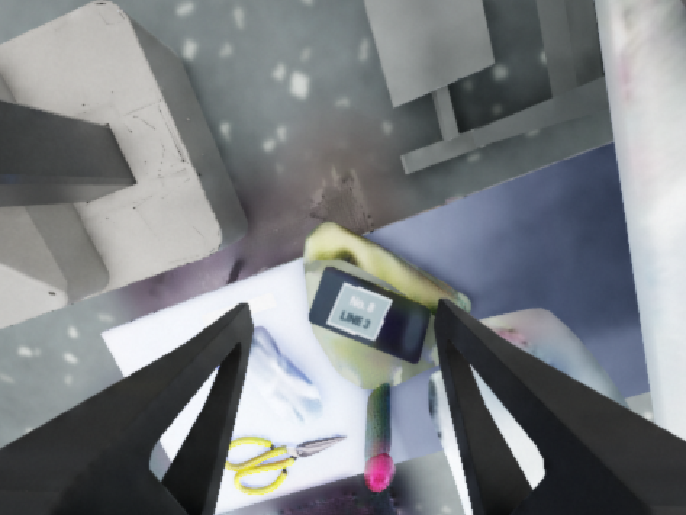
Input: From where the camera stands, is the black phone or the yellow scissors closer? Tell me briefly.
Output: Should be the black phone.
Input: Estimate depth: the marker. In centimetres, please. Tell me briefly.
Output: 41.8cm, roughly.
Input: The black phone, length end to end? In centimetres, please. Answer in a sentence.
Output: I make the black phone about 14.4cm.
